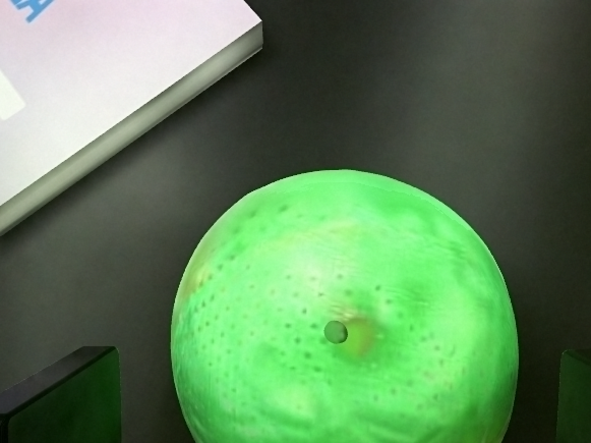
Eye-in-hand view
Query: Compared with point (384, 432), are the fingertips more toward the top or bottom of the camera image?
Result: top
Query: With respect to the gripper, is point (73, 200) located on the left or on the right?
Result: left
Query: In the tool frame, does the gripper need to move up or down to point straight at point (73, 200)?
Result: up
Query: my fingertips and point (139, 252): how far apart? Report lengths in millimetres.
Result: 80 mm
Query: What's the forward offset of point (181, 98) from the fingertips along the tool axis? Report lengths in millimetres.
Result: 61 mm
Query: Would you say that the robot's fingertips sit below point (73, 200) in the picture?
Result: yes
